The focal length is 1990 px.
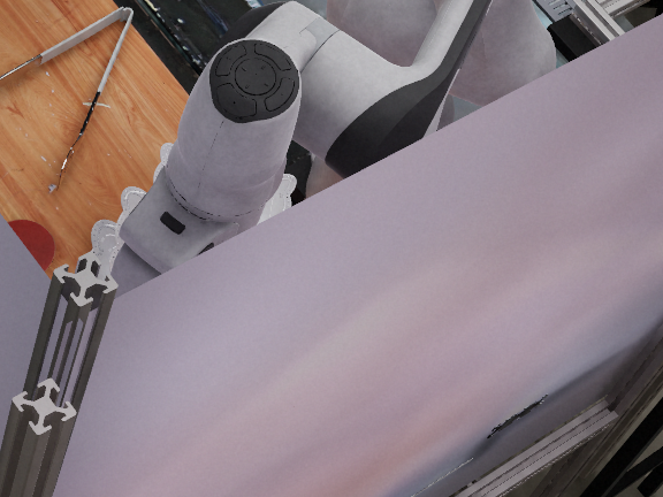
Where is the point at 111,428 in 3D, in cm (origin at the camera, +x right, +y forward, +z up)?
(-16.0, 144.1, -13.1)

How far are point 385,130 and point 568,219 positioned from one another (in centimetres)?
29.1

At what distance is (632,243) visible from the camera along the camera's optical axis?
202.5cm

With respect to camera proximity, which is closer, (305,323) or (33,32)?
(305,323)

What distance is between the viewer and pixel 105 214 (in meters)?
2.350

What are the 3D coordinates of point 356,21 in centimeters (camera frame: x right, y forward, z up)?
(2.6, 210.9, 24.1)

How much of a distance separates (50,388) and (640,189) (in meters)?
0.791

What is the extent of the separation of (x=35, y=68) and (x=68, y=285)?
1.248 metres

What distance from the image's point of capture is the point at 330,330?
5.237ft

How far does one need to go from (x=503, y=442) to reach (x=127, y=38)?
27.06 inches

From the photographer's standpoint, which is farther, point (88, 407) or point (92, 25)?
point (92, 25)

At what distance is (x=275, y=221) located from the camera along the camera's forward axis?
1.316 metres

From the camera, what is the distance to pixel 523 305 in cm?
194.0

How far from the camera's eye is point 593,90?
60.24 inches

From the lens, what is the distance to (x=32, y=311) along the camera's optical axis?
50.30 inches

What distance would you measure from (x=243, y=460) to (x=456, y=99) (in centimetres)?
94.8

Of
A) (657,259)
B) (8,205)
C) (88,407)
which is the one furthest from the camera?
(8,205)

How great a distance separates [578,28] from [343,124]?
1.160 metres

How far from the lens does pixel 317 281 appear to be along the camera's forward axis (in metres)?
1.473

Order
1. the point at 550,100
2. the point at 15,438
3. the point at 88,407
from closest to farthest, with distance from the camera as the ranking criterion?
1. the point at 15,438
2. the point at 88,407
3. the point at 550,100

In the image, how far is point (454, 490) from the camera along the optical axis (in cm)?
248.6

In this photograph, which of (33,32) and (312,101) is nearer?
(312,101)

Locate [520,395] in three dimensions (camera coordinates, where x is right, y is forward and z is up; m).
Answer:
(0.216, 2.278, -0.168)
